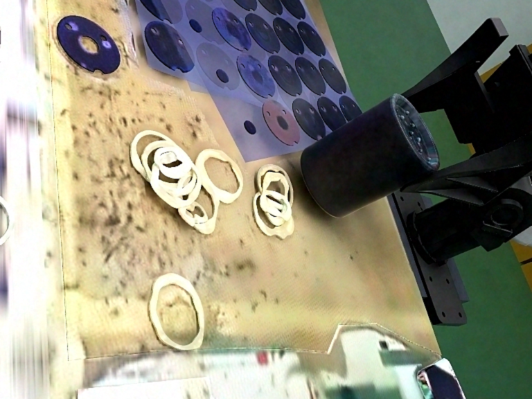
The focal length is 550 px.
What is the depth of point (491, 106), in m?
0.46
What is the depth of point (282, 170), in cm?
48.4
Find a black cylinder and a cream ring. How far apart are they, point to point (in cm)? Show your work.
Black cylinder: pixel (352, 176), depth: about 44.9 cm
Cream ring: pixel (224, 197), depth: about 41.2 cm
Gap in the image plane: about 10.4 cm
Depth gap = 44.9 - 41.2 = 3.7 cm
Total distance = sqrt(gap in the image plane^2 + depth gap^2) = sqrt(10.4^2 + 3.7^2) = 11.0 cm
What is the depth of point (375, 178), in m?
0.44
